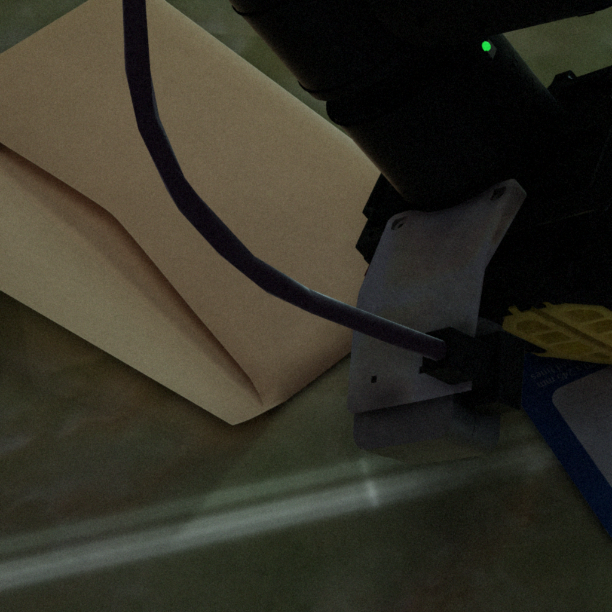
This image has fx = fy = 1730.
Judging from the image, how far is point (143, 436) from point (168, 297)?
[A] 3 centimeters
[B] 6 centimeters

[B]

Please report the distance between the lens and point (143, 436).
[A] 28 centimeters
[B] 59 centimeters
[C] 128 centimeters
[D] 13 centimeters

[B]

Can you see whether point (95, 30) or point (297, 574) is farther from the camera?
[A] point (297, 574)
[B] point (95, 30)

[B]

